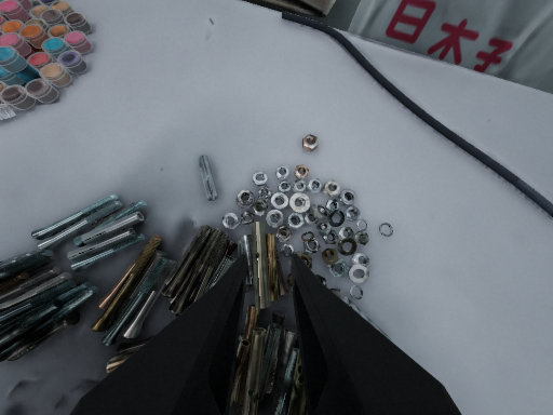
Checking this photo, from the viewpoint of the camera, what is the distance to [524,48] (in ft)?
0.717

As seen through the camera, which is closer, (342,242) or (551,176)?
(342,242)

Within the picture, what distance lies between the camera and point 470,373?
0.139m

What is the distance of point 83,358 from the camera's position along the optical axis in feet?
0.441

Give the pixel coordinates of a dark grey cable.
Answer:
[453, 138]

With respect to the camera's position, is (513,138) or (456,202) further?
(513,138)

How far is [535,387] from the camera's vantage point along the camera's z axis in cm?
13.8

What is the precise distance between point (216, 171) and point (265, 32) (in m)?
0.219

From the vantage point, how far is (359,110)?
0.685ft

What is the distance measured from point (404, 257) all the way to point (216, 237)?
0.571 feet

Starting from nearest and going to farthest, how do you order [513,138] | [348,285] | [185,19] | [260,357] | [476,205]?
[260,357], [348,285], [476,205], [513,138], [185,19]

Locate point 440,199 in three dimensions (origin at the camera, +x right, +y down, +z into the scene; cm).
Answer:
(17.0, -0.8, 18.0)

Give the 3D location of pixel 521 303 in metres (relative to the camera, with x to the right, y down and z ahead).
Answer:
(0.219, 0.086, 0.155)

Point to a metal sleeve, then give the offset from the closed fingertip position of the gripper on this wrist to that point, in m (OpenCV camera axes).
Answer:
[262, 273], offset (-0.006, 0.017, 0.024)

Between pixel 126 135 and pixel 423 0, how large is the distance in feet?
1.245

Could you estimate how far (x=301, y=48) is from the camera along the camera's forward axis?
0.235 meters

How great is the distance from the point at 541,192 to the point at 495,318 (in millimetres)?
151

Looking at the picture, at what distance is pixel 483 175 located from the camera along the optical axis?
7.46 inches

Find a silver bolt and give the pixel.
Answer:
(42, 245)

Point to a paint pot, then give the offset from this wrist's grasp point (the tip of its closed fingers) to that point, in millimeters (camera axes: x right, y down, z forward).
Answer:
[23, 69], offset (-265, -180, 76)

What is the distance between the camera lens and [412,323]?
148 mm
